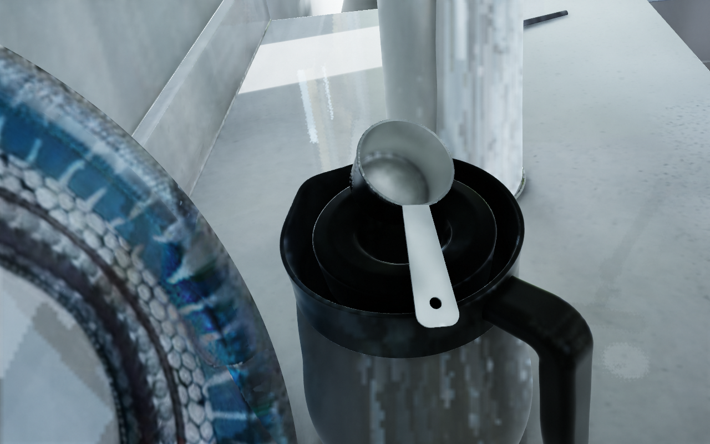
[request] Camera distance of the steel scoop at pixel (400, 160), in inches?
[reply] 12.7 inches.
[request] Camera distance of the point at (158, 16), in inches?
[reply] 26.6 inches.
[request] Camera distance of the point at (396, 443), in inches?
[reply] 12.8 inches.
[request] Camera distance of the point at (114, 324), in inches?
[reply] 12.8 inches.
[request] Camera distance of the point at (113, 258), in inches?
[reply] 13.6 inches.
